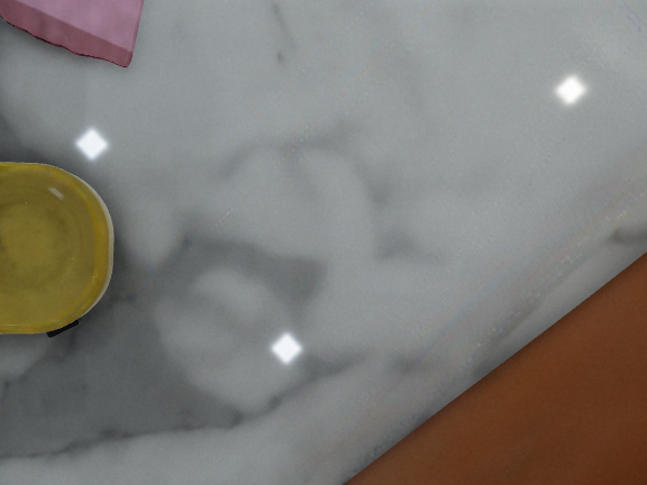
Would the gripper have to move left or right to meet the spot at pixel <520, 387>?

right

vertical distance from gripper axis to the spot at pixel <520, 387> (gripper frame), in inches?

down by 2

